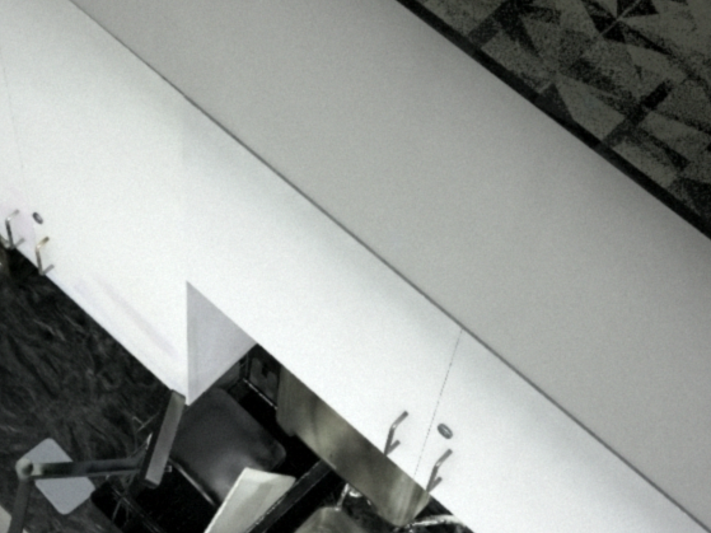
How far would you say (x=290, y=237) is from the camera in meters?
2.057

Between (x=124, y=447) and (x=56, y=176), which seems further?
(x=124, y=447)

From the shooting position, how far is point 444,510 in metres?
3.205

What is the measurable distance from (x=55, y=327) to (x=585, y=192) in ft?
6.919

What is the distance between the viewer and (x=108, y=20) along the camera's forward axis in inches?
79.75

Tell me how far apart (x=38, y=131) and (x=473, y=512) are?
909 mm

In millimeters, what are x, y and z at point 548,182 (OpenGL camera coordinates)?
(190, 83, -1550)

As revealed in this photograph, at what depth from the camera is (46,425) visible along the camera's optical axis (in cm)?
331.0

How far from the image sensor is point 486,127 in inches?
61.58

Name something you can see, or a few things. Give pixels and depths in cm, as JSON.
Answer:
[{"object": "faucet spout", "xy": [424, 522], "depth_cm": 296.3}]

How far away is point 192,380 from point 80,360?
676mm

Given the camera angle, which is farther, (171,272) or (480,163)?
(171,272)

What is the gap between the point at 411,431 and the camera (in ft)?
7.212

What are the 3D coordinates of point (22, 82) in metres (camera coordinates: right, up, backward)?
(-0.510, 0.282, -2.384)

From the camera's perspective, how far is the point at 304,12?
65.54 inches

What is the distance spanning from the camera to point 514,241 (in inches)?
65.73

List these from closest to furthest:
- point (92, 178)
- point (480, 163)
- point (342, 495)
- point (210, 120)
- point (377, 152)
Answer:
point (480, 163), point (377, 152), point (210, 120), point (92, 178), point (342, 495)

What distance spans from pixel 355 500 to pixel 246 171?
4.651 feet
